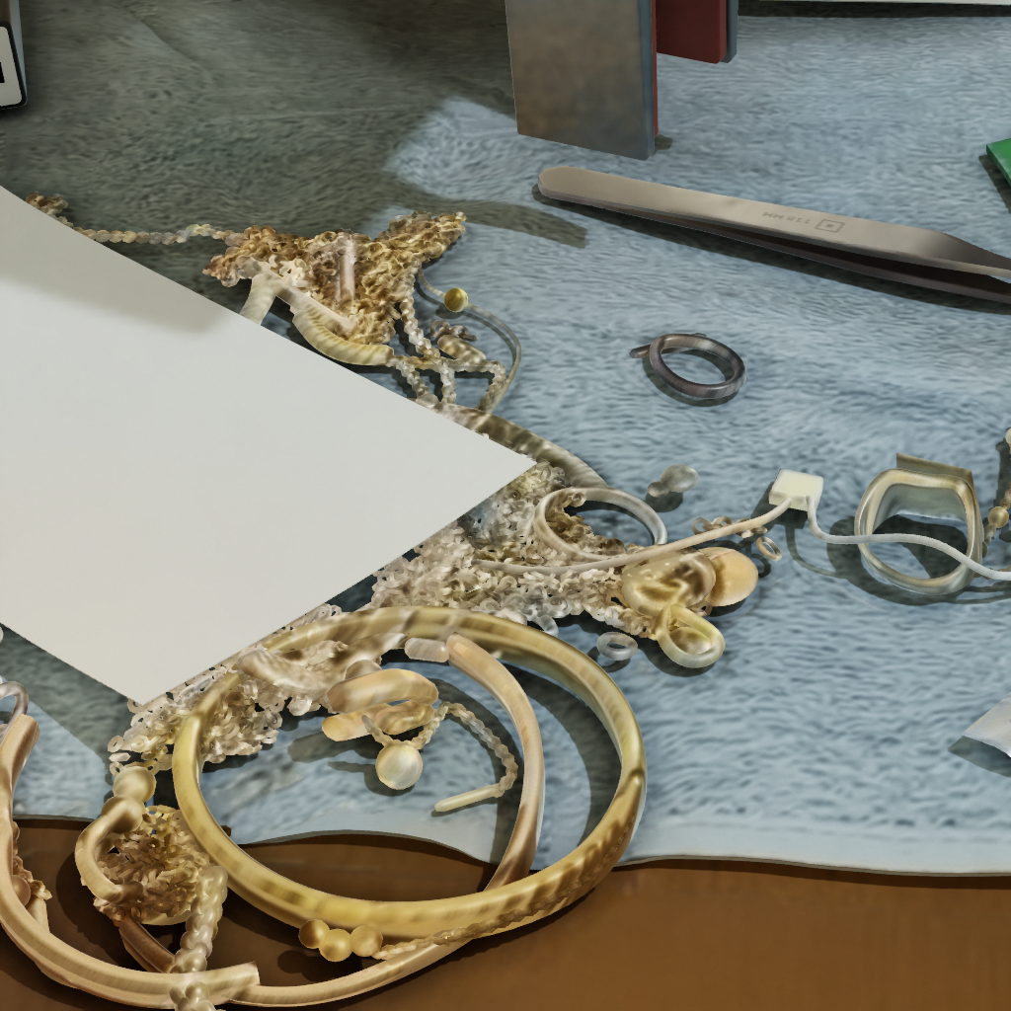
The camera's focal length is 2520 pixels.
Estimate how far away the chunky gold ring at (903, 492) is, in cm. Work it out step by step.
Actual size: about 1.8 cm
Edge pixels: (864, 491), (981, 518)
Size in the image = sqrt((981 - 864)^2 + (518 - 491)^2) = 120 px
Distance = focal length * actual size / size in the image = 2520 * 1.8 / 120 = 37.8 cm
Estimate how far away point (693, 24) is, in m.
0.446
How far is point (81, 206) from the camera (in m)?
0.469
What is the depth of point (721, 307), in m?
0.429
